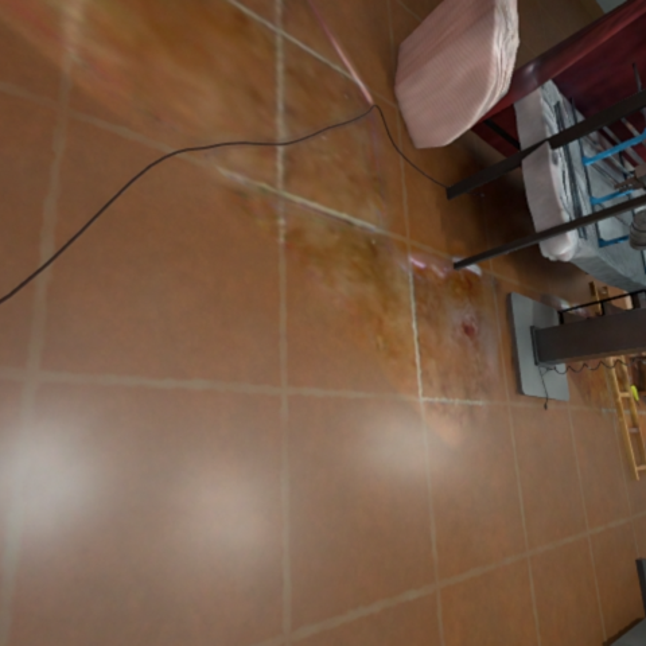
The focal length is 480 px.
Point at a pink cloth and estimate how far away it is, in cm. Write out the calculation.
Position in the image: (429, 70)
Endpoints: (395, 74), (511, 74)
Span in pixels = 511 - 395 = 116 px
Real span ≈ 47.3 cm
Depth = focal length * real span / span in pixels = 480 * 47.3 / 116 = 195.7 cm
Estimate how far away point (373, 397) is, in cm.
155.4
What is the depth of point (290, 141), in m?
1.54
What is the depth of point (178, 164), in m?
1.25
